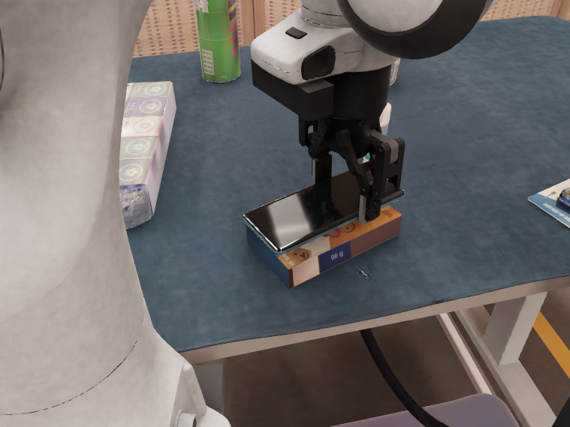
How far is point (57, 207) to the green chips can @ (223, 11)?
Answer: Roughly 684 millimeters
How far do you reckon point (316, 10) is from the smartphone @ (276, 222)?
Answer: Roughly 210 millimeters
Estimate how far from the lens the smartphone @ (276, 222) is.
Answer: Roughly 526 millimeters
